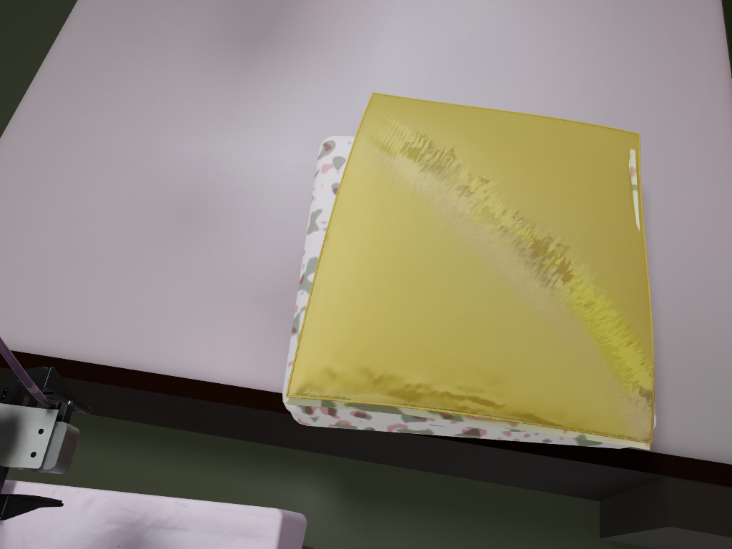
(1) How far does the yellow pillow at (477,303) sit from the spot at (427,235)? Round it.
Solution: 15 centimeters
(2) Need depth of the yellow pillow at (477,303) from the camera. Round it.
Solution: I'd estimate 97 centimeters.
(3) I want to know how far the spot at (387,191) is from the camera. Round it.
Solution: I'd say 108 centimeters.
(4) Is it the spot at (5,387) or the spot at (363,373) that's farther from the camera?
Solution: That's the spot at (363,373).
(5) What's the range from the camera to the spot at (427,235)? Round it.
Solution: It's roughly 103 centimeters from the lens.
